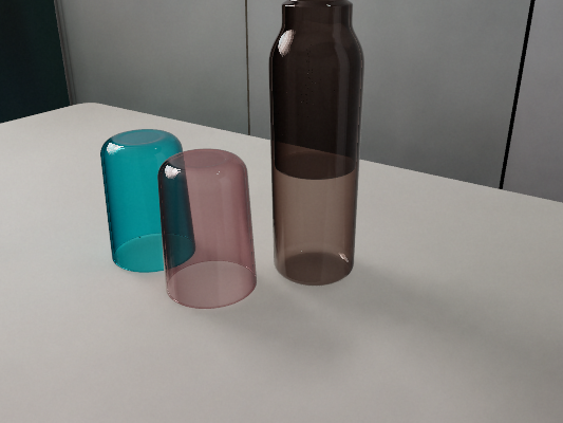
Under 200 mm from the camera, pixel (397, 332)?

no

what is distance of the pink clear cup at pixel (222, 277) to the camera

398 mm

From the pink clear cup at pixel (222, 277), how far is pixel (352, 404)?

129 mm

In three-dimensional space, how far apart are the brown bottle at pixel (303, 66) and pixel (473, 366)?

215 mm

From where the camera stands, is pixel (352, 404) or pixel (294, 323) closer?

pixel (352, 404)

